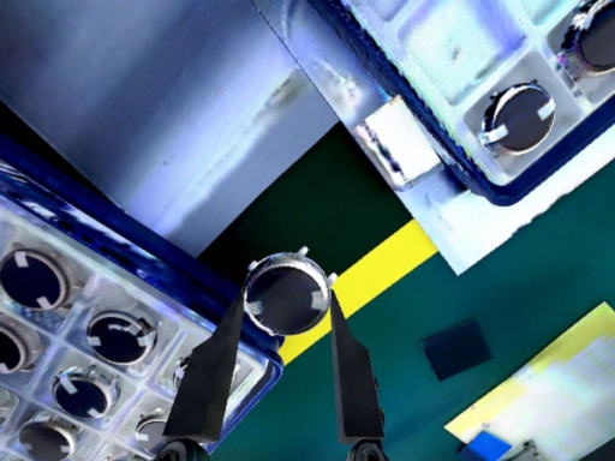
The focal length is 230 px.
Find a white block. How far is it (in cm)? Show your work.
Position in the image: (401, 156)
Endpoints: (374, 111), (419, 183)
Apparent size = sqrt((419 - 374)^2 + (183 - 111)^2) = 85 px
Real size ≈ 5.8 cm
Depth = focal length * real size / apparent size = 230 * 5.8 / 85 = 15.7 cm
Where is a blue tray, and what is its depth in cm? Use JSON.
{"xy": [206, 304], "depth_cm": 16.2}
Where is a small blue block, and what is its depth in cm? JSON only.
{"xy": [490, 445], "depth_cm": 25.1}
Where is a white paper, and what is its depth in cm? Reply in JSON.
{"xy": [532, 409], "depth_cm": 24.2}
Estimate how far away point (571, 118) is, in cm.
15.6
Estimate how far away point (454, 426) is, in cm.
24.7
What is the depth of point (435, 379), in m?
0.235
